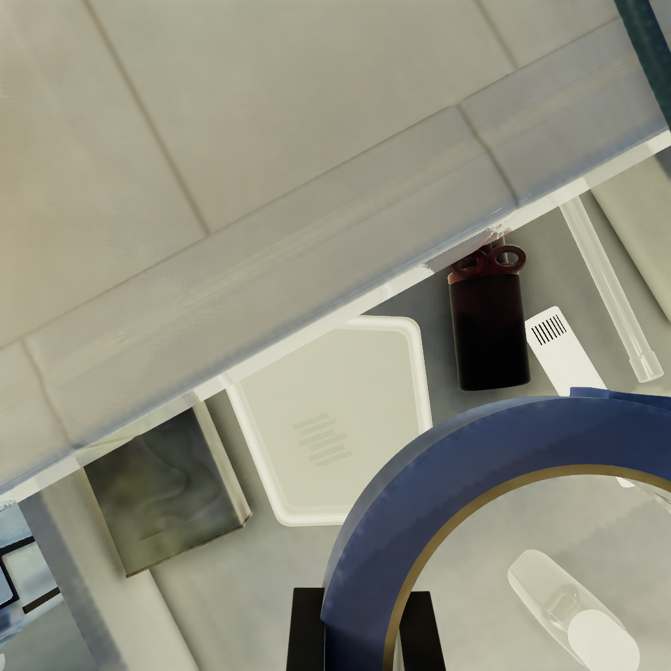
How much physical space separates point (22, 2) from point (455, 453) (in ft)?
0.663

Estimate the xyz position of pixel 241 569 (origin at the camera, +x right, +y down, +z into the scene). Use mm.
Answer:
(-55, 138, 362)

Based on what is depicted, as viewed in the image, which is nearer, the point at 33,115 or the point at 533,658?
the point at 33,115

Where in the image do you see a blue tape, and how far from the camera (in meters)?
(462, 478), 0.120 meters

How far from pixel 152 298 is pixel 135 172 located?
0.137ft

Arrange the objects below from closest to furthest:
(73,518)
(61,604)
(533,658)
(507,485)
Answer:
(507,485) → (73,518) → (533,658) → (61,604)

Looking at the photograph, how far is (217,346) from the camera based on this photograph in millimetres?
190

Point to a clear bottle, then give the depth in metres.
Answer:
(563,597), 0.288 metres

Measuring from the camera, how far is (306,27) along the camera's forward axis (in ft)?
0.660

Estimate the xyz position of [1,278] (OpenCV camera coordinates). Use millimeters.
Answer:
(-106, -18, 196)

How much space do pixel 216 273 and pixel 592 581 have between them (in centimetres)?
29.7

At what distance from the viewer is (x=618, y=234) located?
0.371 m

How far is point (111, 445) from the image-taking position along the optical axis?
0.741ft

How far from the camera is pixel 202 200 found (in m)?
0.197

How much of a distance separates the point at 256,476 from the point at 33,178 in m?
0.221

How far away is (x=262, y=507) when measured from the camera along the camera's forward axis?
0.365m

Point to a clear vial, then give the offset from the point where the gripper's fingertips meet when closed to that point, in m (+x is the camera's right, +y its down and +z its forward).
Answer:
(644, 371), offset (0.171, -0.042, 0.221)

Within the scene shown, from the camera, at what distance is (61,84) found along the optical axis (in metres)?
0.201

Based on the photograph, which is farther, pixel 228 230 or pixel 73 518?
pixel 73 518

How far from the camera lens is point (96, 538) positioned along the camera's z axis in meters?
0.324
